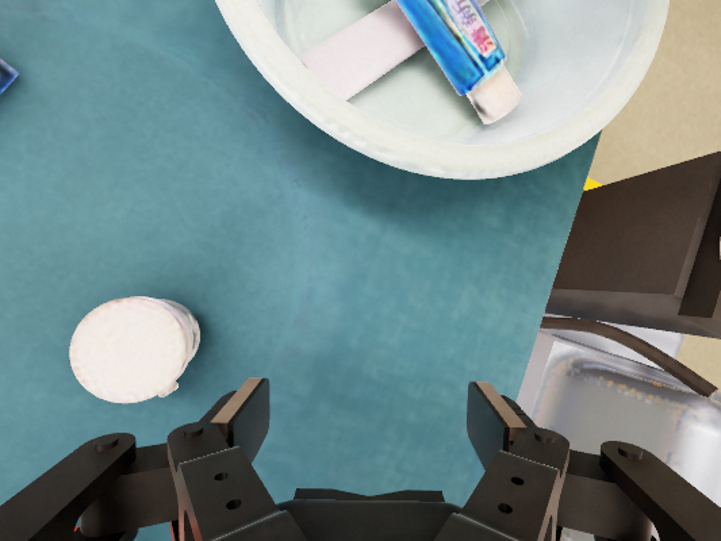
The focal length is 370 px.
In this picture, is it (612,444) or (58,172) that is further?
(58,172)

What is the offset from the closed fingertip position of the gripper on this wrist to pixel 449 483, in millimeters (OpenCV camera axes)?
(64, 109, 131)

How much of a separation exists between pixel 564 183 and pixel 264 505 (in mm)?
315

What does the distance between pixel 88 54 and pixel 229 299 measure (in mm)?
177

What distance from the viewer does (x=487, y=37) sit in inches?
9.07

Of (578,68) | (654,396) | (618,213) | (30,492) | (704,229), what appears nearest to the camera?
(30,492)

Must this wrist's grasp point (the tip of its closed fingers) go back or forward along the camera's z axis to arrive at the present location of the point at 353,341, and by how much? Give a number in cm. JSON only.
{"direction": "forward", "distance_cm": 12.1}

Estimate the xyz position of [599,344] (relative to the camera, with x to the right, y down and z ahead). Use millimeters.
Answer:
(472, 146, 717)

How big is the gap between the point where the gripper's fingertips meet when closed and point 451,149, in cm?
12.3

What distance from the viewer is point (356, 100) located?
26.4cm

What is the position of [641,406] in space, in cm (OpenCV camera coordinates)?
(27.2, 13.2, 35.0)

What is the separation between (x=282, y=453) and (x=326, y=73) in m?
0.26

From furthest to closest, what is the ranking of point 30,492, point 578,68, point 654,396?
point 654,396, point 578,68, point 30,492

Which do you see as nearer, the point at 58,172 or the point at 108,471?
the point at 108,471

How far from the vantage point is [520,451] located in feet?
0.30

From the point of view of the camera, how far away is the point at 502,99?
24.8 cm

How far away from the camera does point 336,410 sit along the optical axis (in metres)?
0.26

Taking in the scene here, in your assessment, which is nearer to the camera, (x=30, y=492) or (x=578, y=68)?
(x=30, y=492)

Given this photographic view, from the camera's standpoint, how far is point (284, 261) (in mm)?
258

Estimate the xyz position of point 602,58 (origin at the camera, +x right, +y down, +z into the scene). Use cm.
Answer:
(14.5, -12.7, 21.8)

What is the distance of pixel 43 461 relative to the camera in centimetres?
23.2

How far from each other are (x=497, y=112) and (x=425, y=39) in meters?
0.07

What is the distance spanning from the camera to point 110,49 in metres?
0.24

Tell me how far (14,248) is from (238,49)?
188 millimetres

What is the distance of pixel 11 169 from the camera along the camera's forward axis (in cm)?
23.2

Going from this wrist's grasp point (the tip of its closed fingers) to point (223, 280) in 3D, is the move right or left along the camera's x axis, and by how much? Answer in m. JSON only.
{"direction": "left", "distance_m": 0.094}

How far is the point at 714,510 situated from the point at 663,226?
37.2 centimetres
